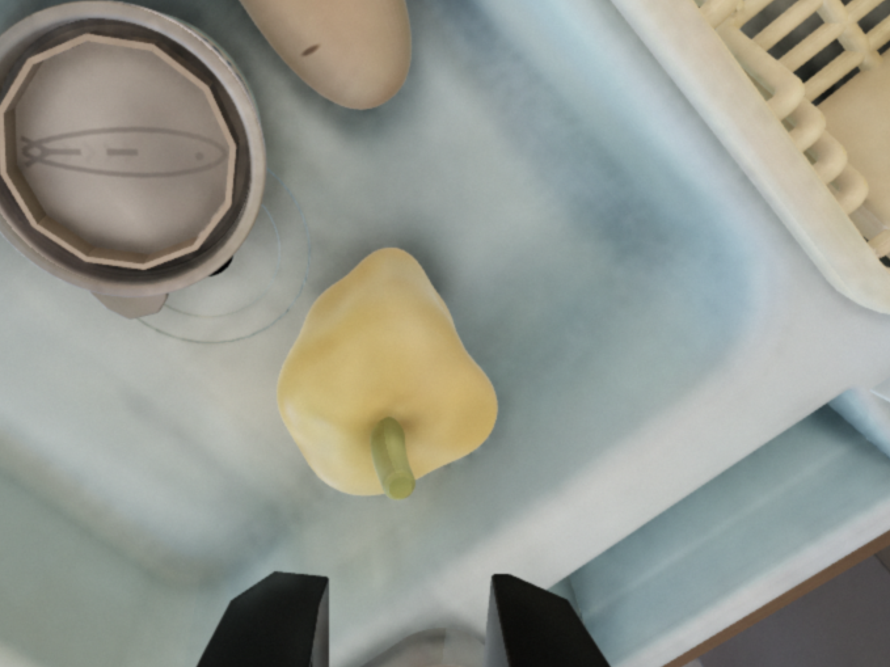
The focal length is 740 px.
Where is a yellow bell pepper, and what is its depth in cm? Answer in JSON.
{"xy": [353, 359], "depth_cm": 15.7}
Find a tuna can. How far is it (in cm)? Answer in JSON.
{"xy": [5, 146], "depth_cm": 16.4}
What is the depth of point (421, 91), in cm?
19.0
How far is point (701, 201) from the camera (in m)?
0.153
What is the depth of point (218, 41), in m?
0.185
